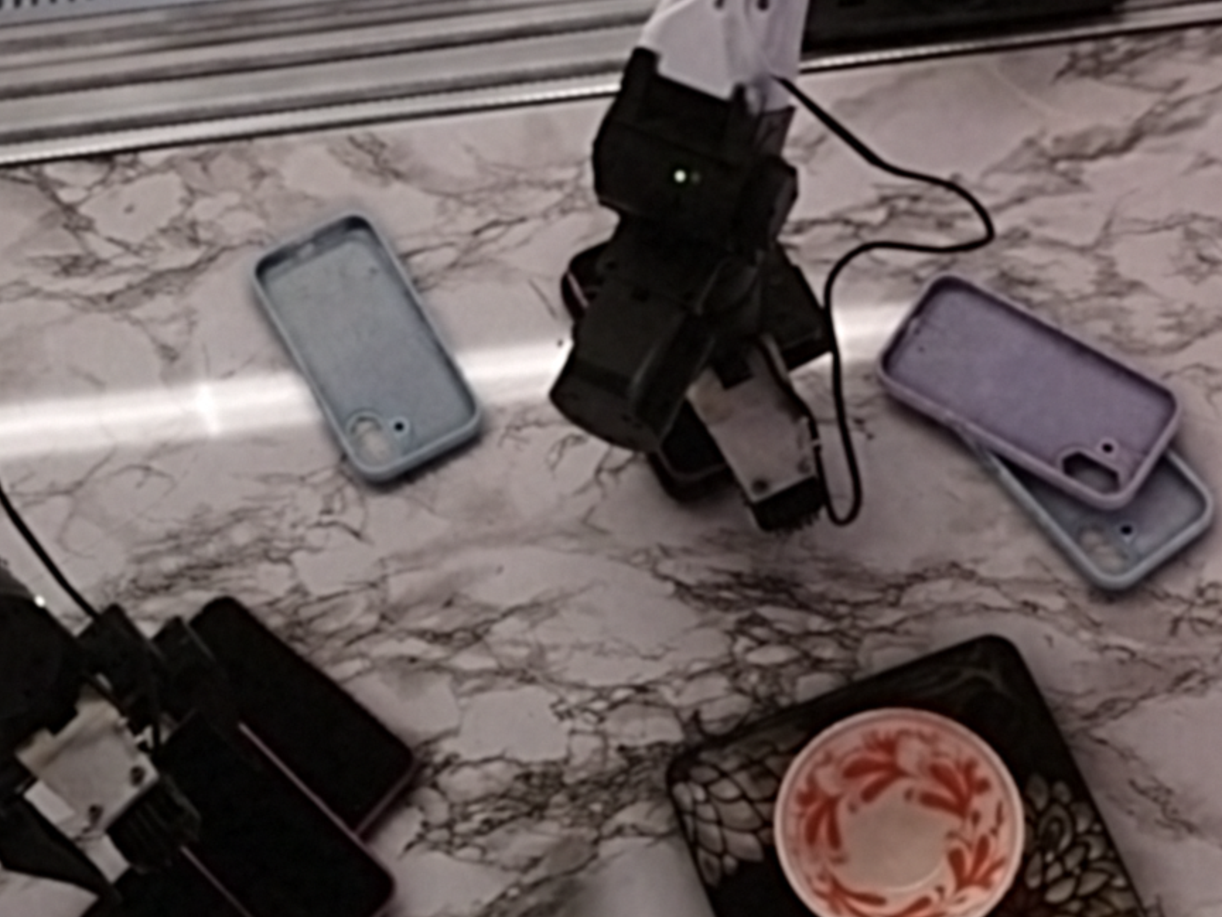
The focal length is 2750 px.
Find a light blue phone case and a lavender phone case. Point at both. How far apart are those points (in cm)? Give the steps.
Light blue phone case: at (368, 297), depth ~ 150.0 cm
Lavender phone case: at (1000, 399), depth ~ 143.8 cm
Difference across the image ~ 34.0 cm
Depth difference = 150.0 - 143.8 = 6.2 cm
Straight-line distance = sqrt(difference across the image**2 + depth difference**2) = sqrt(34.0**2 + 6.2**2) = 34.6 cm
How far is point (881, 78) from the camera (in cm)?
152.7
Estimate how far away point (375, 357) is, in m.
1.486
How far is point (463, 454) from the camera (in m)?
1.467
